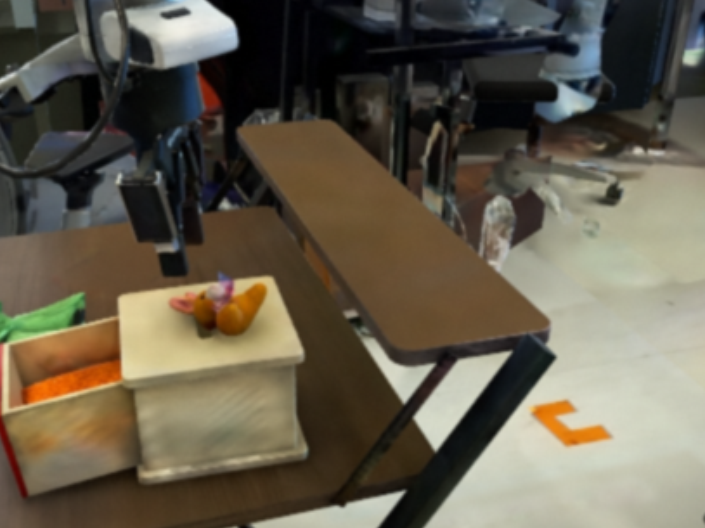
Prompt: In this picture, how far from the camera is the wooden box seen at (153, 414)?
Response: 2.3 ft

Prompt: In this picture, how far from the camera is the orange stuffed animal seen at (206, 312)?
Response: 2.4 ft

Prompt: In this picture, how far from the camera is the point at (601, 350)?
Response: 7.3 ft

Prompt: In this picture, how far from the camera is the point at (536, 412)?
Response: 6.5 ft

